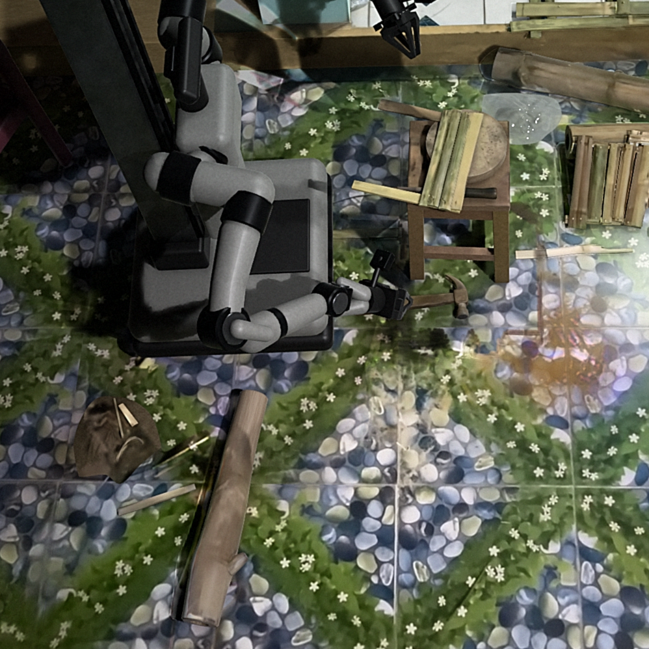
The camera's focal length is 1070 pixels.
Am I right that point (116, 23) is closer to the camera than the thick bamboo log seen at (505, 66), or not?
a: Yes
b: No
a: Yes
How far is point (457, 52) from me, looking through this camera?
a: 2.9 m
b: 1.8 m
a: 2.9 m
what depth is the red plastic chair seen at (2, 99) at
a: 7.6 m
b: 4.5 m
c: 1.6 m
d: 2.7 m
d: 2.7 m
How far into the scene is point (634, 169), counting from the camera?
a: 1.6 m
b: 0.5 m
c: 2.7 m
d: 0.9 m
c: 2.7 m
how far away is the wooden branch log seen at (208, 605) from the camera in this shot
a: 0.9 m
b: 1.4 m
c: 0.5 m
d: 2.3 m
d: 2.3 m
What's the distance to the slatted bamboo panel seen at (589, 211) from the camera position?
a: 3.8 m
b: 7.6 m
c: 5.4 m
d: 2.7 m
d: 2.7 m
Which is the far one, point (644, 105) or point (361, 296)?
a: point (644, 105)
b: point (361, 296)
a: point (644, 105)
